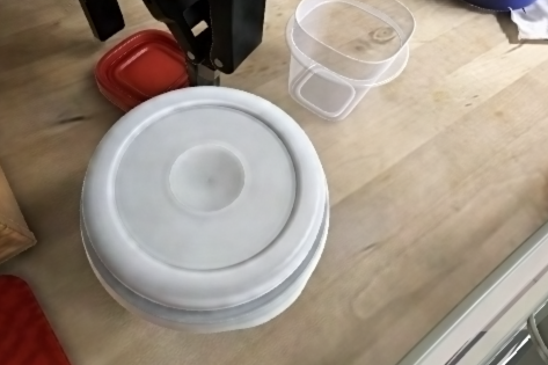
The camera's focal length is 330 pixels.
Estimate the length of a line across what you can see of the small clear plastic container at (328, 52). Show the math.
Actual span ≈ 7.2 cm
Edges: (290, 15), (392, 79)
Span in the image = √((392 - 290)² + (79 - 15)²) = 120 px
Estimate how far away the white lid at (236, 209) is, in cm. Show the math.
Actual span ≈ 8.0 cm
Edges: (79, 209), (329, 209)
Span in the image = 329 - 79 = 250 px
Distance = focal length · actual span / span in the image = 330 · 8.0 / 250 = 10.6 cm
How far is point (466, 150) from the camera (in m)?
0.23
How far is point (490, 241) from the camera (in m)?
0.20
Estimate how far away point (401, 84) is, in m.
0.25
